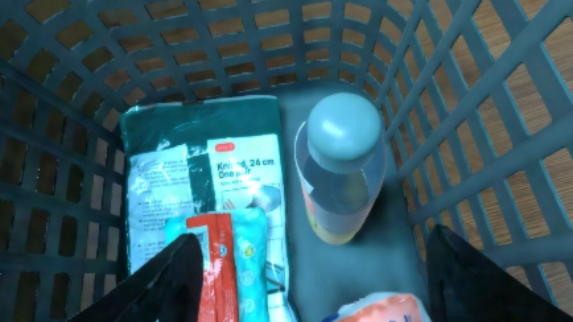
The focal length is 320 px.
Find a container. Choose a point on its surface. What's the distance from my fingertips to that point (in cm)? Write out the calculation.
Where the fingertips would meet: pixel (309, 245), depth ≈ 10.1 cm
Container: pixel (342, 205), depth ≈ 15.2 cm
Ahead = object depth − fingertip depth = 15.2 − 10.1 = 5.1 cm
Right of the fingertips ≈ 1.8 cm
Down from the fingertips ≈ -0.4 cm
Total distance = √(ahead² + right² + down²) = √(5.1² + 1.8² + (-0.4)²) = 5.4 cm
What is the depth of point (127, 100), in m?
0.37
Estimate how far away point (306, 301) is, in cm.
25.2
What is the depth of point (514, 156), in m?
0.13
